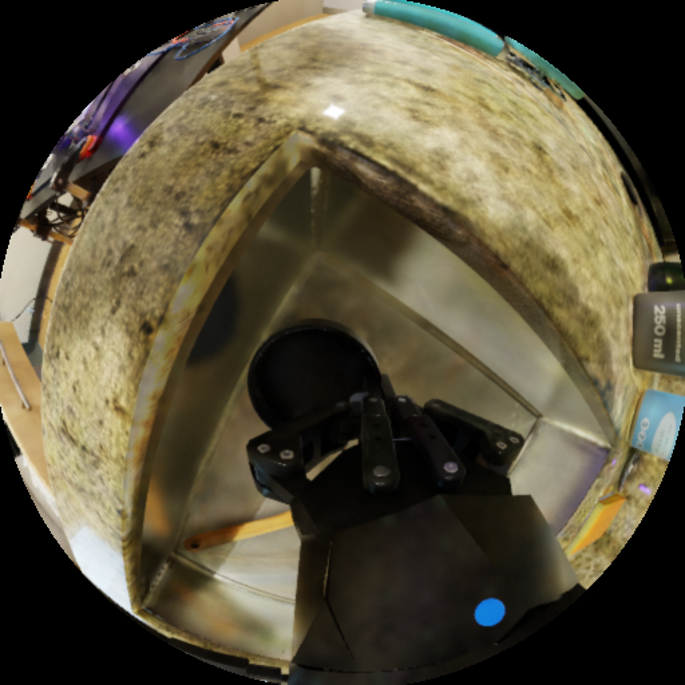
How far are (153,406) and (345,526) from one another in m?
0.090

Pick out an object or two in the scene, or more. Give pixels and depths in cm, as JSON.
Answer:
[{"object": "wooden spatula", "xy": [246, 531], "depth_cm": 21.9}]

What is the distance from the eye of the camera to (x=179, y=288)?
0.066m

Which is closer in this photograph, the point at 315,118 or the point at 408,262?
the point at 315,118

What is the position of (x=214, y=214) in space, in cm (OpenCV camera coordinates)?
(-4.3, -4.3, 6.5)

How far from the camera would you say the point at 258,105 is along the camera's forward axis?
0.062m

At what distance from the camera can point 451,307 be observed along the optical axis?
0.159 metres

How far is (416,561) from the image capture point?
0.092 ft

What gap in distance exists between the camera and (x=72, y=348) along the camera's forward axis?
2.35 inches

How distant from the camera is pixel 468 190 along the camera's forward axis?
0.239 feet

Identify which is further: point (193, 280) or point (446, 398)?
point (446, 398)

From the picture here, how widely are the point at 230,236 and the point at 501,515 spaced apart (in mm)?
116

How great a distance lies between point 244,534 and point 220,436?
0.470 ft

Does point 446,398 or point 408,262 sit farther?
point 446,398

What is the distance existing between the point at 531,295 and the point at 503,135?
3.59 inches

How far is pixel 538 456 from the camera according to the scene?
0.755 ft

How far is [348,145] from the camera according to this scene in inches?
2.65

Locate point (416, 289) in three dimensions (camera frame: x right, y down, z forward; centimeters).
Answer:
(5.5, -3.9, 17.1)
